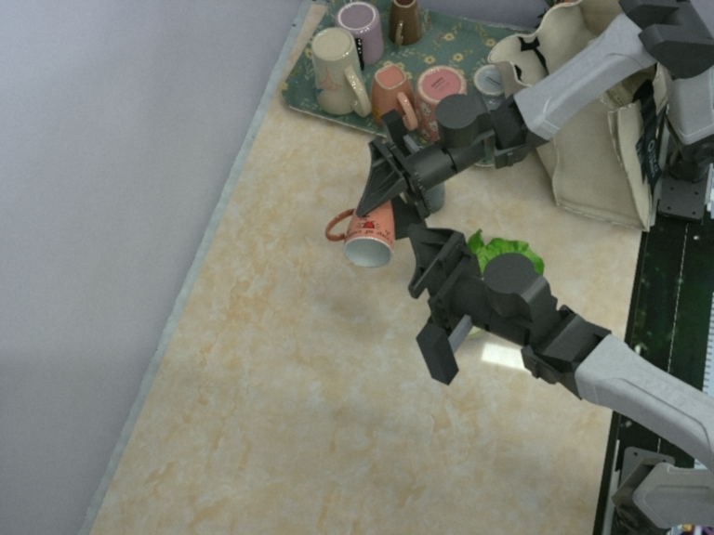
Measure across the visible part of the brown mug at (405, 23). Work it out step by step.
Physical size ≈ 6.5 cm
Edge pixels: (387, 23), (421, 23)
Size in pixels = 421 − 387 = 34 px
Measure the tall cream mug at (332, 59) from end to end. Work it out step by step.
Physical size ≈ 15.9 cm
Edge pixels: (325, 28), (346, 113)
Size in pixels = √((346 − 325)² + (113 − 28)²) = 88 px
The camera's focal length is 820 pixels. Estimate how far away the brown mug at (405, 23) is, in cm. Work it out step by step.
Distance from the camera = focal length × physical size ÷ size in pixels = 820 × 6.5 ÷ 34 = 156.8 cm
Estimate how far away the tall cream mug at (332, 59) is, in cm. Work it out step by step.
Distance from the camera = focal length × physical size ÷ size in pixels = 820 × 15.9 ÷ 88 = 148.2 cm
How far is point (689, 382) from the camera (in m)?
1.237
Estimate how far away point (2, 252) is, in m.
0.901
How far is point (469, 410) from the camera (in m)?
1.250
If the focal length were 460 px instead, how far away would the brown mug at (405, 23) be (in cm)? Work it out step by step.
Distance from the camera = focal length × physical size ÷ size in pixels = 460 × 6.5 ÷ 34 = 87.9 cm
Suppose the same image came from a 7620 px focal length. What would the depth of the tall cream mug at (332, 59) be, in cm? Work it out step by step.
Distance from the camera = focal length × physical size ÷ size in pixels = 7620 × 15.9 ÷ 88 = 1376.8 cm
